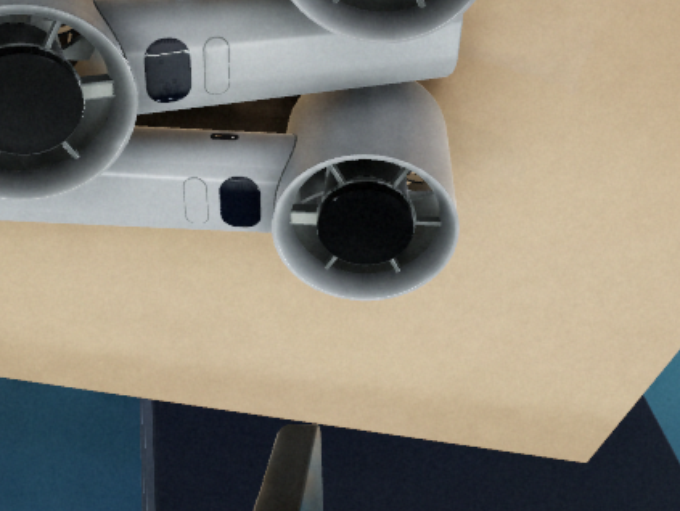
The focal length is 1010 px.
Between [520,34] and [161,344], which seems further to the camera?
[161,344]

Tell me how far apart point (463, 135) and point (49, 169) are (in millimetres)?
149

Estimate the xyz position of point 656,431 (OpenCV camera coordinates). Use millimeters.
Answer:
(266, 148, 835)

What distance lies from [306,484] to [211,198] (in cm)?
19.1

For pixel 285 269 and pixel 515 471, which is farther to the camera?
pixel 515 471

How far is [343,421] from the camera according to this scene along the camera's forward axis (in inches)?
17.87

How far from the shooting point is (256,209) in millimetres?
318

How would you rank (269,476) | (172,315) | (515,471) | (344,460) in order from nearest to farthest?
(269,476) → (172,315) → (344,460) → (515,471)

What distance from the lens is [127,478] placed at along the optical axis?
1067 mm

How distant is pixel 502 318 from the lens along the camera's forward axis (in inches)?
16.81

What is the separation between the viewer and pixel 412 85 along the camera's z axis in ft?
1.081

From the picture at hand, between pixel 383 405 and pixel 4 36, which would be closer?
pixel 4 36

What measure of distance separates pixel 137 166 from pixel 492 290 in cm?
16.8

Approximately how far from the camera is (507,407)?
466 mm

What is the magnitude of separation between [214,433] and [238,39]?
424mm

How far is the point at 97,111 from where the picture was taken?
288 millimetres

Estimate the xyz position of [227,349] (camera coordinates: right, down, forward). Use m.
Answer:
(-0.046, 0.038, 0.413)

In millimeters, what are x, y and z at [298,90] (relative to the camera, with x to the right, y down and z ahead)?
(-12, -49, 304)

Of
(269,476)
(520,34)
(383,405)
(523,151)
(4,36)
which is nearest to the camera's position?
(269,476)

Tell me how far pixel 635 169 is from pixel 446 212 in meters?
0.115

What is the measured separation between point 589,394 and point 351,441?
0.266 m

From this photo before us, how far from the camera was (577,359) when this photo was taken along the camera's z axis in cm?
45.2

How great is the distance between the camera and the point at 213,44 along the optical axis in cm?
28.3
